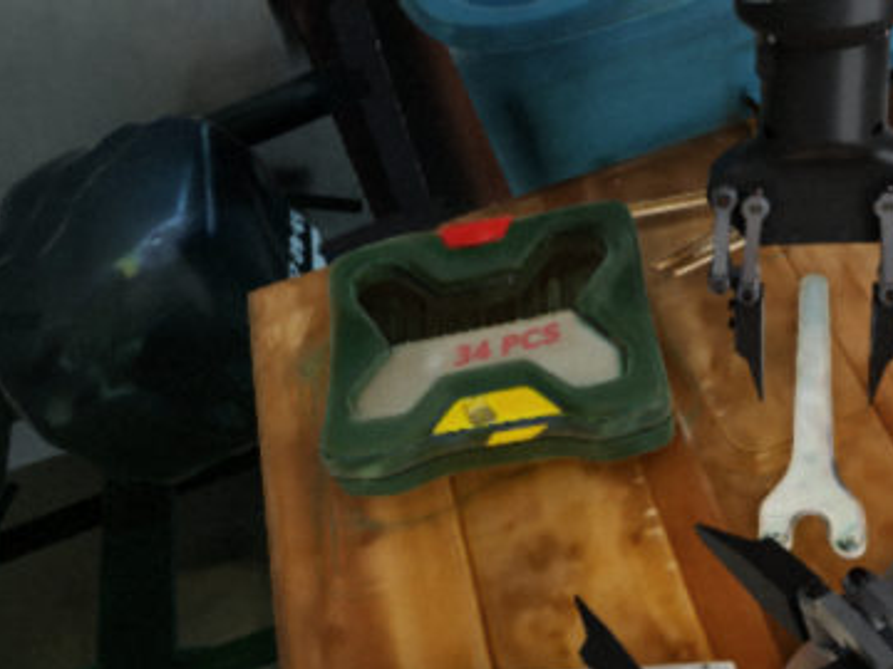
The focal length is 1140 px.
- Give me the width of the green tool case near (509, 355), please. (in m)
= 0.167
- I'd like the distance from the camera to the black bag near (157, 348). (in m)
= 1.027
